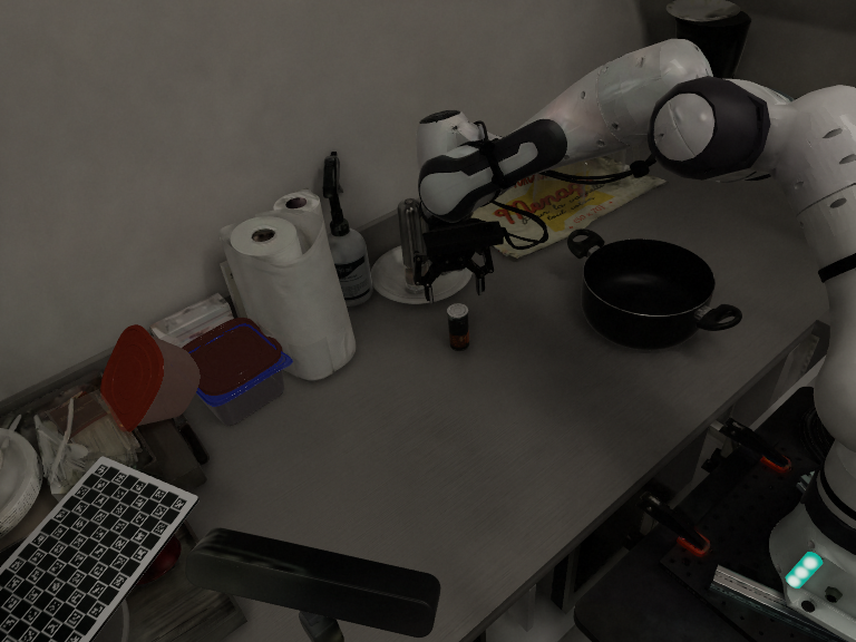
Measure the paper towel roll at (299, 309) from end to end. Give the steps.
True span ≈ 32.5 cm
Opposite edges: (265, 211), (323, 377)
Span in pixels = √((323 - 265)² + (377 - 211)²) = 176 px
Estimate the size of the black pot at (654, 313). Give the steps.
True span ≈ 27.6 cm
Opposite edges: (582, 284), (738, 309)
Span in pixels = √((738 - 582)² + (309 - 284)²) = 158 px
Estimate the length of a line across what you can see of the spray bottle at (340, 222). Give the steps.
True span ≈ 30.9 cm
Opposite edges: (323, 161), (363, 301)
Span in pixels = √((363 - 323)² + (301 - 161)²) = 146 px
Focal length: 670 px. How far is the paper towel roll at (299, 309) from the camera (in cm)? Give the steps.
Depth = focal length × true span / span in pixels = 670 × 32.5 / 176 = 123.7 cm
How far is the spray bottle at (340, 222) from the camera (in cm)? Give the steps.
Depth = focal length × true span / span in pixels = 670 × 30.9 / 146 = 141.8 cm
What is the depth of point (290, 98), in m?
1.229
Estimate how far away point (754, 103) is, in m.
0.661
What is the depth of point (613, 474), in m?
1.068
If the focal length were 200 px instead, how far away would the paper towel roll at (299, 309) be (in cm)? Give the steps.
Depth = focal length × true span / span in pixels = 200 × 32.5 / 176 = 36.9 cm
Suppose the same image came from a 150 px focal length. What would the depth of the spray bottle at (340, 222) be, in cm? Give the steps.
Depth = focal length × true span / span in pixels = 150 × 30.9 / 146 = 31.7 cm
